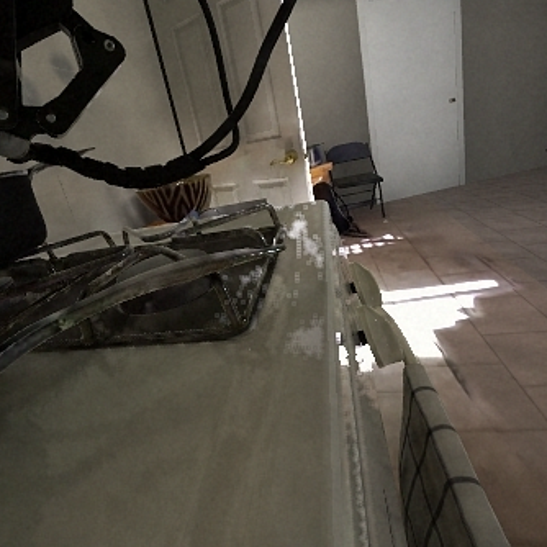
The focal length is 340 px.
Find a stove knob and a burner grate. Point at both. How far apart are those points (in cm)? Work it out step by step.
Stove knob: at (384, 349), depth: about 26.3 cm
Burner grate: at (131, 257), depth: about 28.1 cm
Difference across the image: about 21.5 cm
Depth difference = 28.1 - 26.3 = 1.8 cm
Distance = sqrt(difference across the image^2 + depth difference^2) = sqrt(21.5^2 + 1.8^2) = 21.6 cm
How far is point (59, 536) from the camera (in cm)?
10.9
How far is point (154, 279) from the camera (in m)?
0.180
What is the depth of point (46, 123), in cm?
16.3
